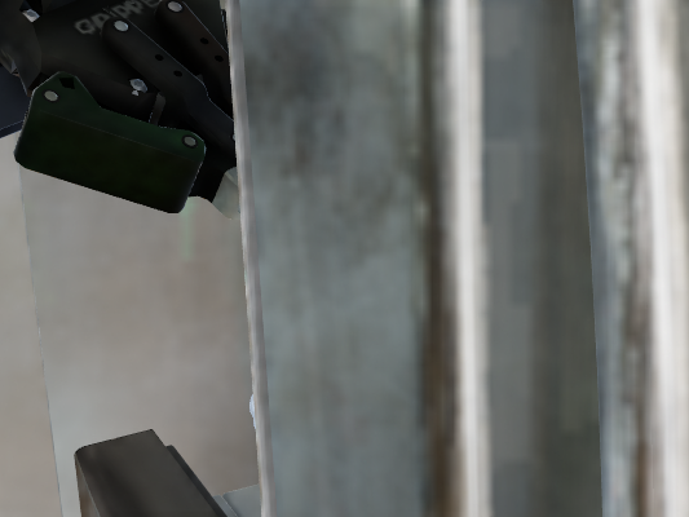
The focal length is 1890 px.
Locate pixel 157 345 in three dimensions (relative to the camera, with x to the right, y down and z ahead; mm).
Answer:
(-207, 96, 2081)

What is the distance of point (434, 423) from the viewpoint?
478 mm

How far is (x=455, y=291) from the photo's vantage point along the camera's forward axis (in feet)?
1.514

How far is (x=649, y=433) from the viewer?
43.2 centimetres

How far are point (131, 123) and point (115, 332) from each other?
1459 mm

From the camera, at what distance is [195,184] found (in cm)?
62.4

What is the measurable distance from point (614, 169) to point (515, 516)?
0.119 m

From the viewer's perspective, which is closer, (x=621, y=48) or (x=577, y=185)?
(x=621, y=48)

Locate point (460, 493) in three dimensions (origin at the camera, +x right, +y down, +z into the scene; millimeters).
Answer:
(30, 60, 484)

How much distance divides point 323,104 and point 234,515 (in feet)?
3.700

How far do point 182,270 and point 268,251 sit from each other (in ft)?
5.026

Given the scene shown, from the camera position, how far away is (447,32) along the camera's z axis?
1.427 ft

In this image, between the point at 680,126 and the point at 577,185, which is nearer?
the point at 680,126

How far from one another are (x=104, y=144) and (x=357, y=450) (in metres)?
0.151

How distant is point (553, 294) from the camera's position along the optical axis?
0.476 metres

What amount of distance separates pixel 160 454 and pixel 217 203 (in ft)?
3.216

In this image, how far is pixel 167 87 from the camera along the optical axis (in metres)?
0.627

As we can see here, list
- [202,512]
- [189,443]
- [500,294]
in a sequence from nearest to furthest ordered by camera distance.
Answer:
[500,294] < [202,512] < [189,443]

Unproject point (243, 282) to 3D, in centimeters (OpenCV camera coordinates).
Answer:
(-11.2, 2.7, 209.8)

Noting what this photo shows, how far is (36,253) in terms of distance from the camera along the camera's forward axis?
6.495 feet

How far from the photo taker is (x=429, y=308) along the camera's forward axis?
1.526 ft

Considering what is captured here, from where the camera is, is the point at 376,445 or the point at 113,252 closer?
the point at 376,445

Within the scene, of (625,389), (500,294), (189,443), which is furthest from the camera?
(189,443)
